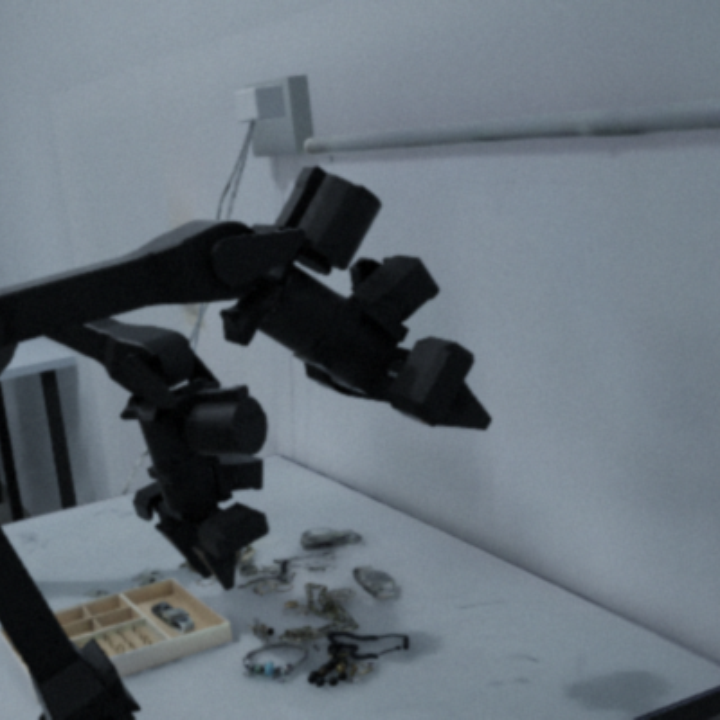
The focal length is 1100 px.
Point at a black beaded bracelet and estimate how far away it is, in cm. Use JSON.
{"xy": [319, 675], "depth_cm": 107.7}
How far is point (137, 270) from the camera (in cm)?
77.4
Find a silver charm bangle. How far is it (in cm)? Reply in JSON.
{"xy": [247, 665], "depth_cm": 111.0}
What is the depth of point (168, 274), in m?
0.779
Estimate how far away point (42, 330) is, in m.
0.755
